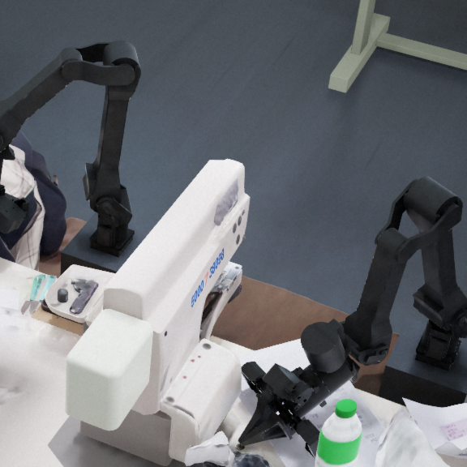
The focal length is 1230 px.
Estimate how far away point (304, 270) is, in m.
3.440
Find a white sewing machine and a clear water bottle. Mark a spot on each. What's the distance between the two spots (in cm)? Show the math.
White sewing machine: at (152, 377), depth ~ 175.3 cm
Clear water bottle: at (345, 444), depth ~ 170.2 cm
Offset in the image plane ~ 28.1 cm
Depth offset = 175.3 - 170.2 = 5.1 cm
Distance = sqrt(offset in the image plane**2 + depth offset**2) = sqrt(28.1**2 + 5.1**2) = 28.6 cm
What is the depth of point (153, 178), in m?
3.740
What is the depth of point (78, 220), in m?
2.795
